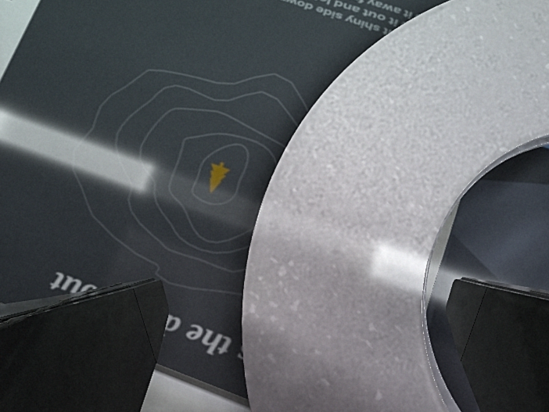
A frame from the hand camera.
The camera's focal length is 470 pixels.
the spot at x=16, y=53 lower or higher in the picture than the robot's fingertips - higher
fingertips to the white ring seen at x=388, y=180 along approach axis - 3cm
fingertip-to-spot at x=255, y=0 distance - 10cm
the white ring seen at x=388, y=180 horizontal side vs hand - right
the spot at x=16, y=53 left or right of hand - left
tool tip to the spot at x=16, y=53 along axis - 8cm
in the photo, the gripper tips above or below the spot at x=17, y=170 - below
